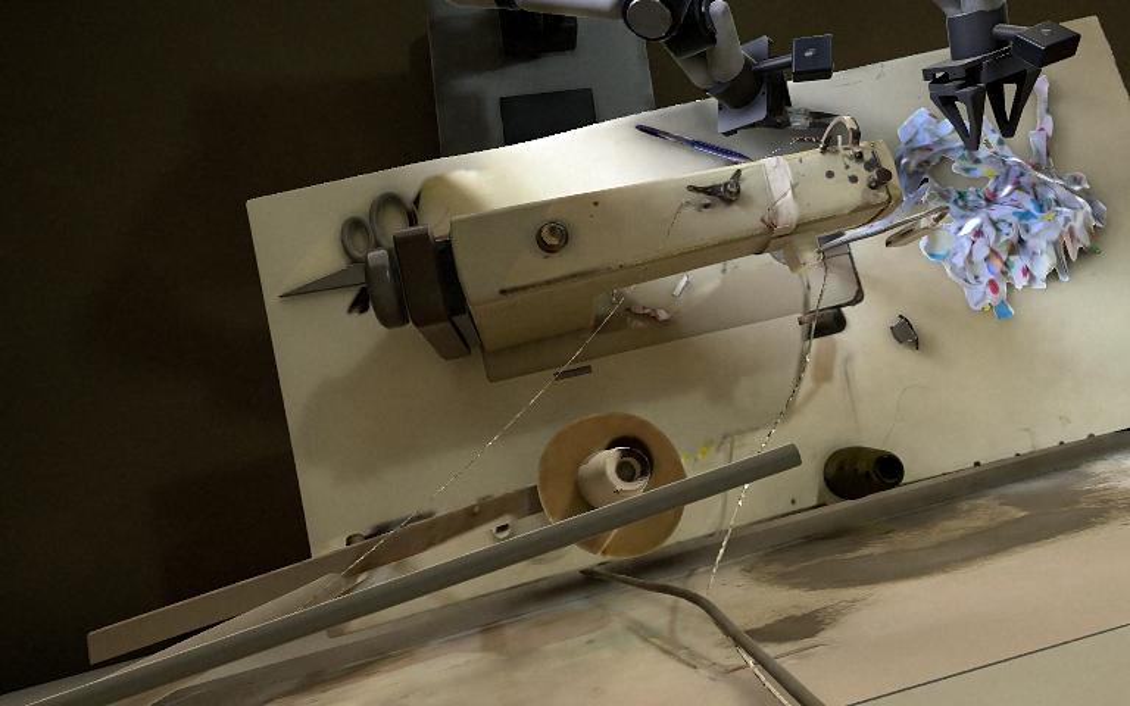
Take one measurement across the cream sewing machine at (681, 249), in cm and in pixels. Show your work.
True size ≈ 47.9 cm
Edge pixels: (410, 319), (901, 193)
Size in the image = √((901 − 410)² + (319 − 193)²) = 507 px
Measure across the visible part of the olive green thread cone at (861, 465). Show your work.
True size ≈ 5.4 cm
Edge pixels: (855, 445), (870, 494)
Size in the image = √((870 − 855)² + (494 − 445)²) = 51 px
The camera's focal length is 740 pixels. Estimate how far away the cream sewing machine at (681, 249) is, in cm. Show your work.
Distance = focal length × true size / size in the image = 740 × 47.9 / 507 = 69.9 cm
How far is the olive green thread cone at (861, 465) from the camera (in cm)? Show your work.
Distance = focal length × true size / size in the image = 740 × 5.4 / 51 = 78.4 cm
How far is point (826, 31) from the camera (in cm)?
183.9
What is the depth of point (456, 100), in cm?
157.1
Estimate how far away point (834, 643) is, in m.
0.482
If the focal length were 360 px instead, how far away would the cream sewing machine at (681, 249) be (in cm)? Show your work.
Distance = focal length × true size / size in the image = 360 × 47.9 / 507 = 34.0 cm
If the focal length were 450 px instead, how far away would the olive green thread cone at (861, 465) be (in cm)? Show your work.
Distance = focal length × true size / size in the image = 450 × 5.4 / 51 = 47.6 cm
